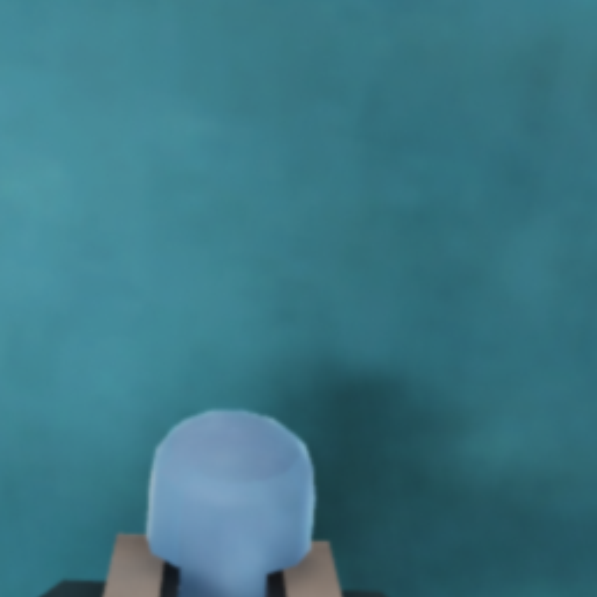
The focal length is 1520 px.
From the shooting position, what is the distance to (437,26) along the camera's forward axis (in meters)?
0.16

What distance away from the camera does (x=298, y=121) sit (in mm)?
168

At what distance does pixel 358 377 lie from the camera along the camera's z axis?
18.3cm

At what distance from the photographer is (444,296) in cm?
17.8

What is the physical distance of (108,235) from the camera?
0.570ft

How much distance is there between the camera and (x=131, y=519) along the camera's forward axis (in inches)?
7.57

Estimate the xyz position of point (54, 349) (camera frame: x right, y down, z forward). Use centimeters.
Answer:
(-2.9, 0.6, 18.1)

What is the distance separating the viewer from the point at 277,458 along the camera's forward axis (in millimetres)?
144

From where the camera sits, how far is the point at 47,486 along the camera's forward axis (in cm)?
19.0

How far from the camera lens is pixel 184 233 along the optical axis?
174 mm
